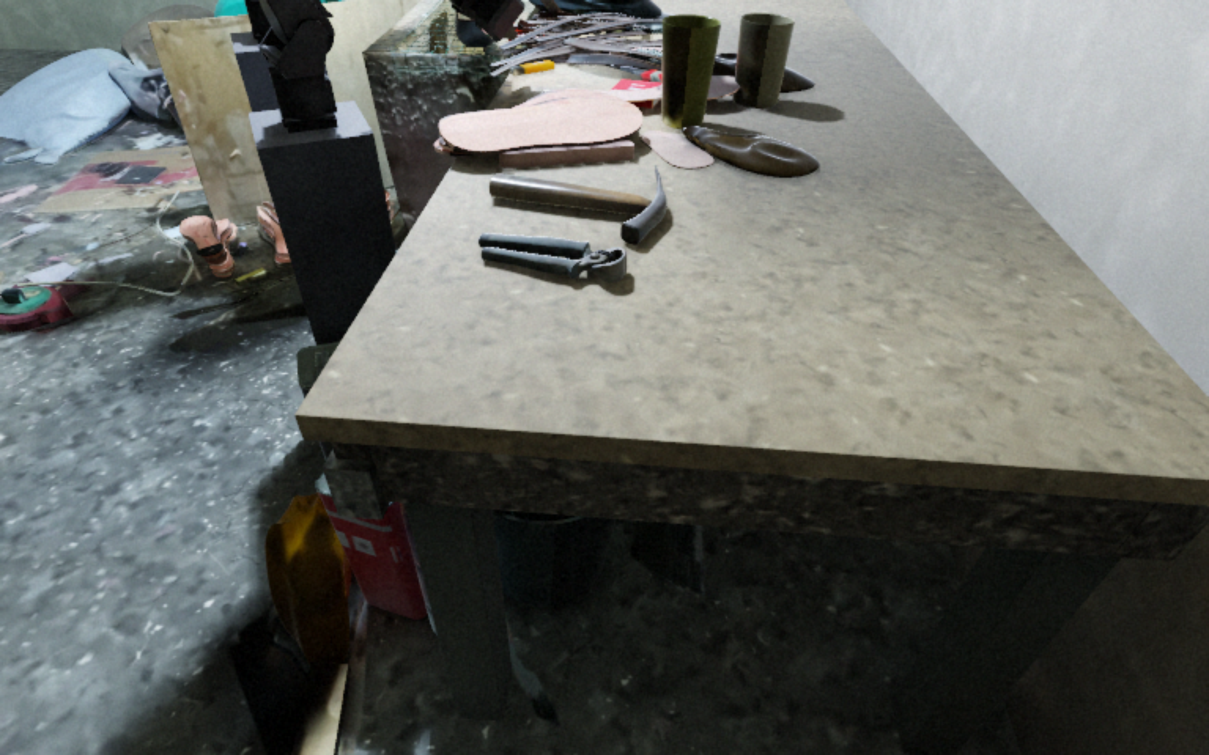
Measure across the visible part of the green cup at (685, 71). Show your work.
True span ≈ 6.4 cm
Endpoints: (663, 71), (713, 72)
Span in pixels = sqrt((713 - 663)^2 + (72 - 71)^2) = 50 px
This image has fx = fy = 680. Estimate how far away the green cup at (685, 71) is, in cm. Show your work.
Distance = focal length * true span / span in pixels = 680 * 6.4 / 50 = 87.0 cm
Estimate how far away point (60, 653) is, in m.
0.911
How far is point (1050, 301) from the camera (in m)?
0.607
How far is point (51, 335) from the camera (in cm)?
143.4
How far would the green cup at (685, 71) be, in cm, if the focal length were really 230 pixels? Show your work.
Distance = focal length * true span / span in pixels = 230 * 6.4 / 50 = 29.4 cm
